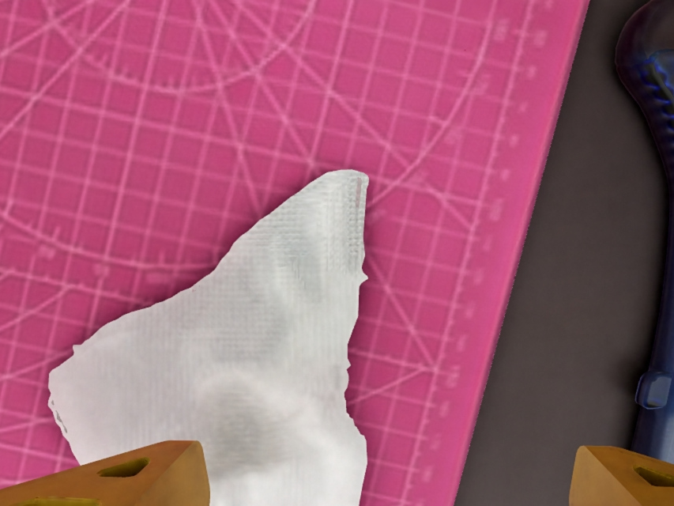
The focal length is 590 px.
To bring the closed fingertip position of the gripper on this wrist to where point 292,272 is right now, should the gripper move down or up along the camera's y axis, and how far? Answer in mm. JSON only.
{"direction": "up", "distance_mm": 29}

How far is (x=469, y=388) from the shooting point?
0.17 metres

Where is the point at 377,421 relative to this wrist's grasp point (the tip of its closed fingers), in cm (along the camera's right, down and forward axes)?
(0.4, 1.5, 8.1)

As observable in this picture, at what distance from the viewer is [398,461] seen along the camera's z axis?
0.18 meters

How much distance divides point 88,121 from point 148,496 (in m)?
0.13

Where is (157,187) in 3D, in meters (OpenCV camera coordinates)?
(-0.051, -0.019, 0.172)

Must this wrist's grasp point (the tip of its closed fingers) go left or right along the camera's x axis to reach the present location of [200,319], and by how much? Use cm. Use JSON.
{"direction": "left", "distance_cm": 4.4}

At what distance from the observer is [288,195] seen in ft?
0.56

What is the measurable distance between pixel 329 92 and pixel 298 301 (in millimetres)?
61

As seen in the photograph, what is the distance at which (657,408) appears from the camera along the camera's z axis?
16.9 cm

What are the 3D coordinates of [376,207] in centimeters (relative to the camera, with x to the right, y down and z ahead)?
(1.2, -1.3, 17.3)

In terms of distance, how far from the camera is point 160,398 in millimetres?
157

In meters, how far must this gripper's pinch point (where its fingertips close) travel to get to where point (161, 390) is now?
0.08

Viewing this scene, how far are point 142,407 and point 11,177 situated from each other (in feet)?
0.25

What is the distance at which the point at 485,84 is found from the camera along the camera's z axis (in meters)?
0.17

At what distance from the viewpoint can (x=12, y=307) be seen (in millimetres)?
173

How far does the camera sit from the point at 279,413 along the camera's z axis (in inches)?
6.18

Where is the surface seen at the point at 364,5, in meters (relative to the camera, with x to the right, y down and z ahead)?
(0.008, -0.071, 0.170)

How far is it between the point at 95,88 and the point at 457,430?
144 mm

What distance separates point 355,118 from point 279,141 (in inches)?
0.90

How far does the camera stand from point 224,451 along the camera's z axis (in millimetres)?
157

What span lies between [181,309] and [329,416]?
49 millimetres
